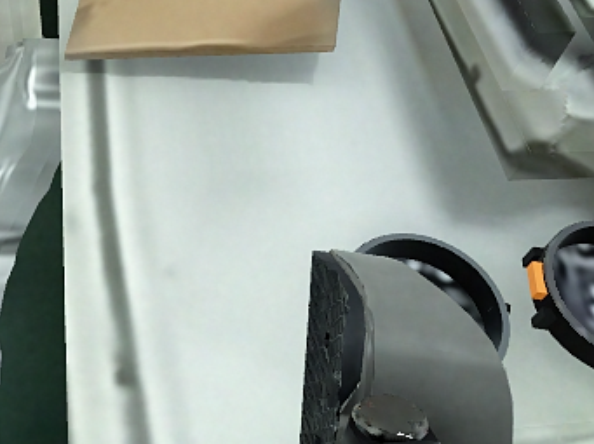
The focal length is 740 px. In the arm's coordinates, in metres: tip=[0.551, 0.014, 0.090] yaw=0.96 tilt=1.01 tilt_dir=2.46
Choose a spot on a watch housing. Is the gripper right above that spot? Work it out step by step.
Watch housing: pixel (580, 274)
Where the gripper would land: (142, 434)
Offset right in the image ≈ 0.128 m
Offset up in the image ≈ 0.051 m
Image right, in the arm's axes = (cos(yaw), sin(yaw)) = (cos(0.96), sin(0.96)) = (0.574, 0.819)
Image up, in the arm's axes = (-sin(yaw), cos(yaw)) = (-0.819, 0.574)
Move = offset right × image right + offset up × image up = 0.128 × (0.574, 0.819) + 0.051 × (-0.819, 0.574) = (0.032, 0.134) m
Goal = tip + move = (0.551, 0.014) + (0.032, 0.134) = (0.583, 0.148) m
Distance to move = √(0.032² + 0.134²) = 0.138 m
Lined up (within 0.02 m)? 0.138 ≥ 0.02, so no
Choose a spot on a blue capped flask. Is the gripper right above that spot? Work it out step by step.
Blue capped flask: pixel (0, 0)
Where the gripper would land: (142, 434)
Offset right in the image ≈ -0.067 m
Offset up in the image ≈ 0.198 m
Image right, in the arm's axes = (cos(yaw), sin(yaw)) = (cos(0.96), sin(0.96)) = (0.574, 0.819)
Image up, in the arm's axes = (-sin(yaw), cos(yaw)) = (-0.819, 0.574)
Move = offset right × image right + offset up × image up = -0.067 × (0.574, 0.819) + 0.198 × (-0.819, 0.574) = (-0.201, 0.059) m
Goal = tip + move = (0.551, 0.014) + (-0.201, 0.059) = (0.350, 0.073) m
Distance to move = √((-0.201)² + 0.059²) = 0.209 m
Lined up (within 0.02 m)? 0.209 ≥ 0.02, so no
